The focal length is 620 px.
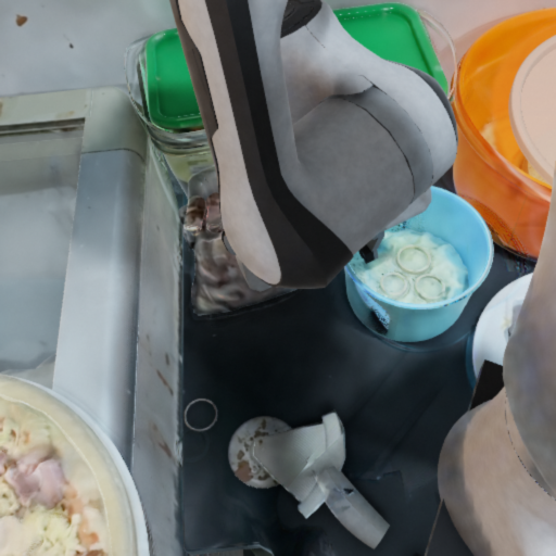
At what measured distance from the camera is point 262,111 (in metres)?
0.328

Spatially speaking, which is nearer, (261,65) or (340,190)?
(261,65)

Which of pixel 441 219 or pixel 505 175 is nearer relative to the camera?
pixel 505 175

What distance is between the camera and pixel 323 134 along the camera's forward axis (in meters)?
0.395

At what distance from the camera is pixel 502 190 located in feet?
2.305

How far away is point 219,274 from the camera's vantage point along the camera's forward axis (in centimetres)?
70.2

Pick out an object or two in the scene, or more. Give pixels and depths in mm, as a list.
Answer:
- blue bowl (457, 216): 722 mm

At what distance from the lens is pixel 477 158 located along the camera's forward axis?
0.712 m

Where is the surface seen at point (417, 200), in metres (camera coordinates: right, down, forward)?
(0.136, -0.076, 0.605)

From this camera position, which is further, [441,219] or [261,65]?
[441,219]

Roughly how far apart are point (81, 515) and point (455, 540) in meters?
0.270

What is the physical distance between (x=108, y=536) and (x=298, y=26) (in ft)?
1.239

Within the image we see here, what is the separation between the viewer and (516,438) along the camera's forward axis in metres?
0.336

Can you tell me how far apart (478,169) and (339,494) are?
397 mm

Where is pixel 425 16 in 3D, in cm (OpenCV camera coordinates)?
(19.2, -34.0, 80.9)

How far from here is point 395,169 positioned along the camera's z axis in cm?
40.0

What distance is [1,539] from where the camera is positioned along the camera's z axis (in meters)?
0.445

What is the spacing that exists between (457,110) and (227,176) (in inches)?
17.18
